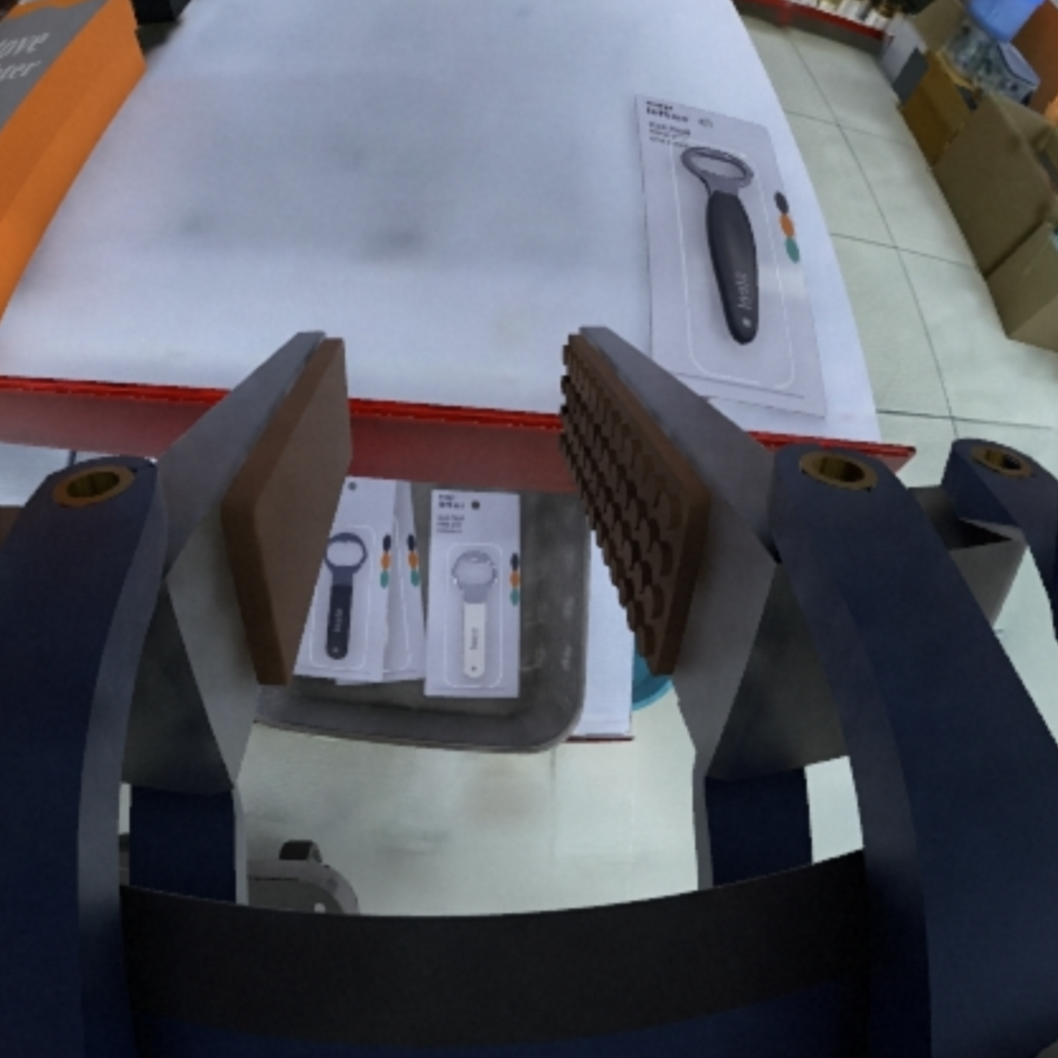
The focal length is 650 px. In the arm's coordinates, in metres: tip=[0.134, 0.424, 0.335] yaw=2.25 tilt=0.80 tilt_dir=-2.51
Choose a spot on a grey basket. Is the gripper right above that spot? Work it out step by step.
Grey basket: at (556, 617)
Spot straight below the gripper: (423, 638)
Gap right in the image ≈ 0.096 m
Gap up in the image ≈ 0.010 m
Image right, in the arm's axes = (cos(yaw), sin(yaw)) = (cos(2.25), sin(2.25)) = (-0.628, 0.778)
Image up, in the arm's axes = (-sin(yaw), cos(yaw)) = (-0.778, -0.628)
Move = gap right · image right + gap up · image up = 0.096 · (-0.628, 0.778) + 0.010 · (-0.778, -0.628) = (-0.068, 0.068) m
Goal = tip + move = (0.134, 0.424) + (-0.068, 0.068) = (0.066, 0.492) m
Distance to move = √((-0.068)² + 0.068²) = 0.096 m
Lined up (within 0.02 m)? 0.096 ≥ 0.02, so no
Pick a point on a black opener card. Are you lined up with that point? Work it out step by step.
Black opener card: at (726, 348)
Spot straight below the gripper: (423, 638)
Gap right in the image ≈ 0.104 m
Gap up in the image ≈ 0.065 m
Image right, in the arm's axes = (cos(yaw), sin(yaw)) = (cos(2.25), sin(2.25)) = (-0.628, 0.778)
Image up, in the arm's axes = (-sin(yaw), cos(yaw)) = (-0.778, -0.628)
Move = gap right · image right + gap up · image up = 0.104 · (-0.628, 0.778) + 0.065 · (-0.778, -0.628) = (-0.116, 0.040) m
Goal = tip + move = (0.134, 0.424) + (-0.116, 0.040) = (0.018, 0.464) m
Distance to move = √((-0.116)² + 0.040²) = 0.123 m
Lined up (within 0.02 m)? 0.123 ≥ 0.02, so no
